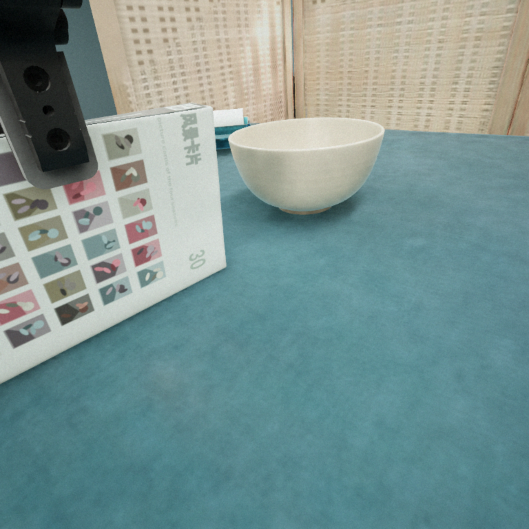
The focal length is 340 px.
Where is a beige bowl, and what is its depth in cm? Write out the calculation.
Position in the image: (271, 159)
Endpoints: (236, 166), (373, 166)
Size in the image = 373 - 236 = 137 px
Real size: about 9.9 cm
Depth = focal length * real size / size in the image = 340 * 9.9 / 137 = 24.6 cm
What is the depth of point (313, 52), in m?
0.832
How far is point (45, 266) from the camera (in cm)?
14.1
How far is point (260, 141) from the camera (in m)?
0.311
